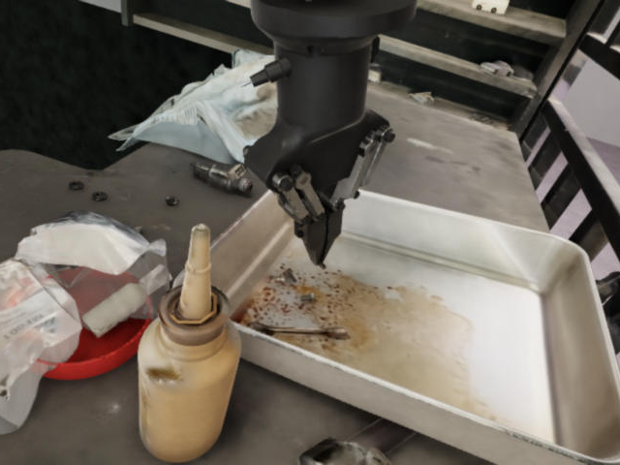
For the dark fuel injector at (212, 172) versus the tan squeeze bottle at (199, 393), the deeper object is the dark fuel injector.
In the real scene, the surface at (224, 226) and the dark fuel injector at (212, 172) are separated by 7.3cm, point to point.
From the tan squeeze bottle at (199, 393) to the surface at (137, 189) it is 29.9cm.
